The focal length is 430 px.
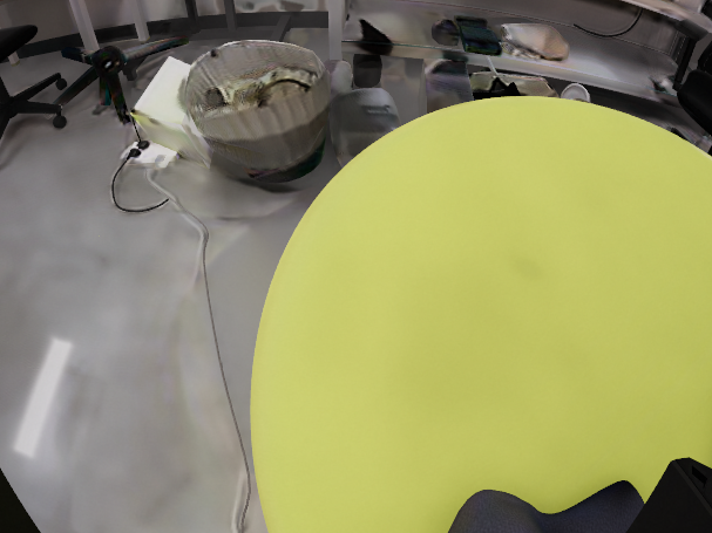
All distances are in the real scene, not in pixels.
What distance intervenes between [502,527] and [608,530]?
79 mm

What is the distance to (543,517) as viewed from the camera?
18.7cm

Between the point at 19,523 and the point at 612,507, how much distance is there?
0.825 ft

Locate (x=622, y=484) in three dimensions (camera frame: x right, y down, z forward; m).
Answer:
(0.154, 0.127, 0.195)

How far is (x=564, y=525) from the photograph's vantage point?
0.18 metres

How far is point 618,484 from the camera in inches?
7.73

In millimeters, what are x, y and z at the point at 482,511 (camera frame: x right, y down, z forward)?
(58, 112, 169)

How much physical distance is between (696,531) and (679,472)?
0.035 feet

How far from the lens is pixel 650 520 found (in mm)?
54

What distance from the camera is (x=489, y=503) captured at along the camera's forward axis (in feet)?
0.57

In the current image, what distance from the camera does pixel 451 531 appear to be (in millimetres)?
174

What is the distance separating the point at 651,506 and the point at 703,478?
0.036 feet

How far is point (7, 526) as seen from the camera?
0.149 feet

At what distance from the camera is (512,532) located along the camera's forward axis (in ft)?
0.49

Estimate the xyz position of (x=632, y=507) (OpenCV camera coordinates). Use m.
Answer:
(0.153, 0.134, 0.178)

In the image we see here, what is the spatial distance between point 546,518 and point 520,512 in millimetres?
40

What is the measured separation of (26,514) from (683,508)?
0.11 m

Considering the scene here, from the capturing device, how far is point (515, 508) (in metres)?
0.17
